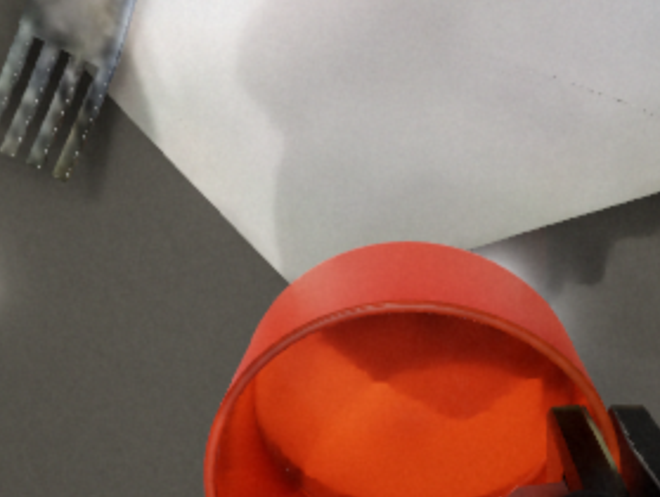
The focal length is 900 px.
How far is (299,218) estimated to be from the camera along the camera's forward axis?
0.756 ft

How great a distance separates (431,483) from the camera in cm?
19.4

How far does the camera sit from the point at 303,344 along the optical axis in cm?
18.0

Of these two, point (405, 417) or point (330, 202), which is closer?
point (405, 417)

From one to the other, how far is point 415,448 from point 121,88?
0.371 ft

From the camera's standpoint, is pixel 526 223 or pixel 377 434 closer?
pixel 377 434

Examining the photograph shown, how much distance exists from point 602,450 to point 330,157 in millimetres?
109

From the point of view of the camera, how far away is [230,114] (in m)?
0.226

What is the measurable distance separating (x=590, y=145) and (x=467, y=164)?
30 millimetres

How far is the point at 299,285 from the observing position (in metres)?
0.168

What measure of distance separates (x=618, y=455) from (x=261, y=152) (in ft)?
0.390

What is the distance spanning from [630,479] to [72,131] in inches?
6.02

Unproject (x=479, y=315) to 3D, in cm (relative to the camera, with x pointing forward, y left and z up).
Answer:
(14.0, -2.4, -1.1)

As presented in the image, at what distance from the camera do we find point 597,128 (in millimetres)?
214

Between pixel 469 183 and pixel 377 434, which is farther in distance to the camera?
pixel 469 183

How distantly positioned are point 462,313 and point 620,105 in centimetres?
9.8

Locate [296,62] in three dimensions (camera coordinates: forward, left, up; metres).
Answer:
(0.221, 0.008, 0.044)

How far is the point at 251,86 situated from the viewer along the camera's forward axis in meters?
0.224

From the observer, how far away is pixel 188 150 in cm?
23.0

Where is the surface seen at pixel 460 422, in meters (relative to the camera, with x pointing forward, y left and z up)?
(0.186, -0.027, -0.037)

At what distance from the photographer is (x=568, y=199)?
0.219m
